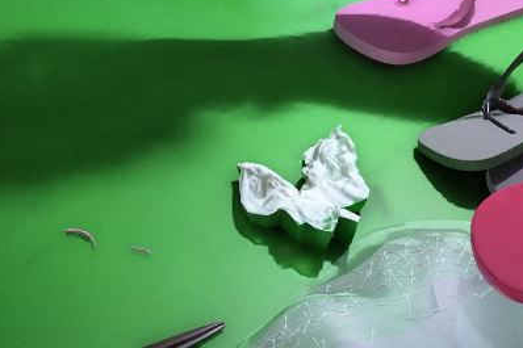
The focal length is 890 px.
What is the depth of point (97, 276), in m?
0.438
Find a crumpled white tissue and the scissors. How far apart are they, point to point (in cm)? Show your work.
Crumpled white tissue: pixel (327, 210), depth: about 46.7 cm
Scissors: pixel (204, 332), depth: about 41.3 cm
Difference across the image: about 7.7 cm
Depth difference = 46.7 - 41.3 = 5.4 cm
Total distance = sqrt(difference across the image^2 + depth difference^2) = sqrt(7.7^2 + 5.4^2) = 9.4 cm
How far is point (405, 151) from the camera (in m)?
0.545
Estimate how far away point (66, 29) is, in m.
0.617
